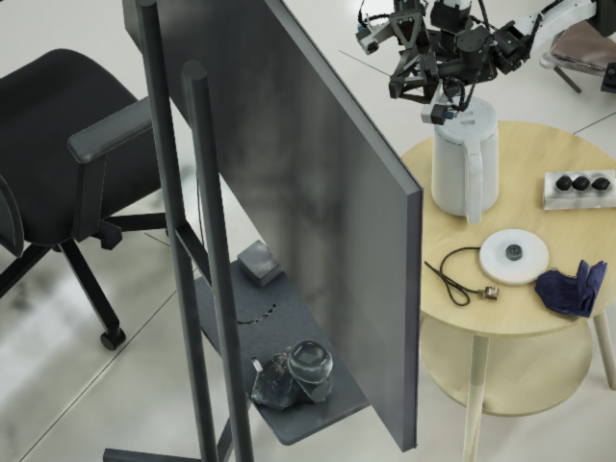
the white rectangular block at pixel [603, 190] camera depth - 4.5 m
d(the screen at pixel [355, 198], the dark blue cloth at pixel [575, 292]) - 1.0 m
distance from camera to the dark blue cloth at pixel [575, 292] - 4.3 m
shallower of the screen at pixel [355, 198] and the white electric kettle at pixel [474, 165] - The screen
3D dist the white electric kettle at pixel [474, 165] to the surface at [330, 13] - 1.7 m
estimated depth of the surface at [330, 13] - 5.9 m
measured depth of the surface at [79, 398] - 5.1 m
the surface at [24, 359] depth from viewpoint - 5.2 m
